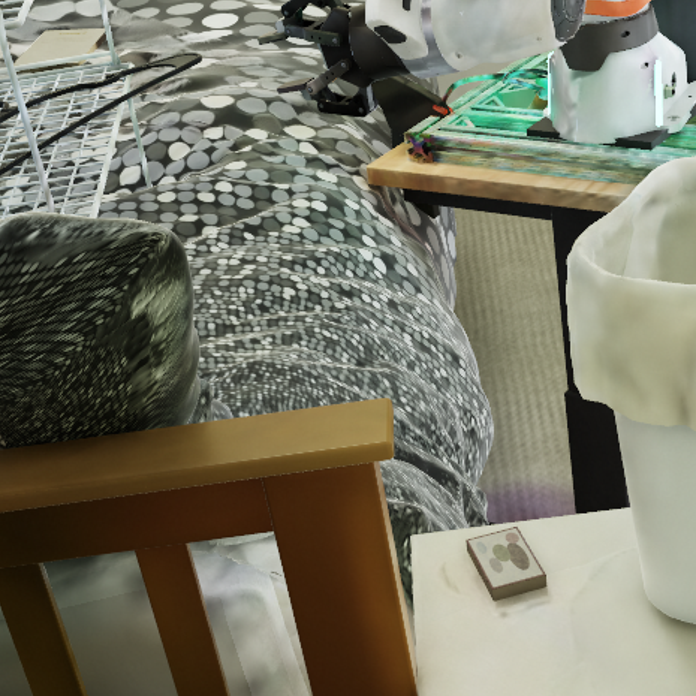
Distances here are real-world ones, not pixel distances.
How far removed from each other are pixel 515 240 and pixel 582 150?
1633 mm

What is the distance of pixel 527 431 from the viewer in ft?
8.792

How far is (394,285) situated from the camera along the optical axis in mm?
1786

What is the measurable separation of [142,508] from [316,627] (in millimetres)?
146

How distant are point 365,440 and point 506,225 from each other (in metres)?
2.595

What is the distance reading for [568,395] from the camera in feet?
6.431

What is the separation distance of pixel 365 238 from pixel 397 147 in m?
0.226

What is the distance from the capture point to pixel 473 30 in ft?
4.691

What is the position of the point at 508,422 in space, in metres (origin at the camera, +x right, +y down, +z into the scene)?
(0.289, 0.134, 2.718)

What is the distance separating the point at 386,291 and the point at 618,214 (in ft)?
2.369

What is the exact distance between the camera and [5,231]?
0.967m

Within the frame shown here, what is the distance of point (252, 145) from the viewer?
6.470ft

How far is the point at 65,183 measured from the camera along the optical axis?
1992 millimetres

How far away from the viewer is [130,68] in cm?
178.5

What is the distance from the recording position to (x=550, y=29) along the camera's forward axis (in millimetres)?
1400

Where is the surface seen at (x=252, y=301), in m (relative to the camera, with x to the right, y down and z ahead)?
(-0.097, -0.047, 1.585)

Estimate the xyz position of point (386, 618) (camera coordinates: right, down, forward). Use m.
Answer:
(0.026, 0.187, 1.039)

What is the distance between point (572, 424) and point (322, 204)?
445 mm
